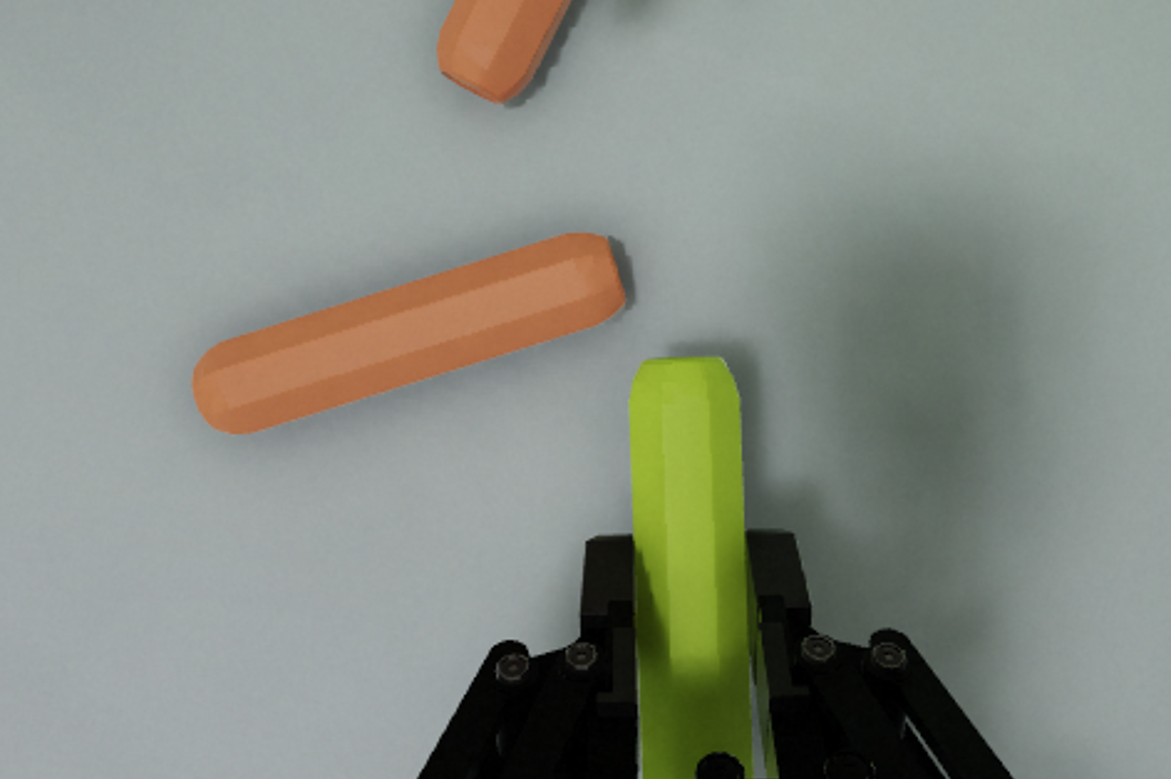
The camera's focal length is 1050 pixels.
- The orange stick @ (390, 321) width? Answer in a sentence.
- It's about 1.9 cm across.
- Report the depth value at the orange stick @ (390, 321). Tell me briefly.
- Approximately 19.8 cm.
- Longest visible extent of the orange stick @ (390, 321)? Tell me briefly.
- 8.3 cm end to end.
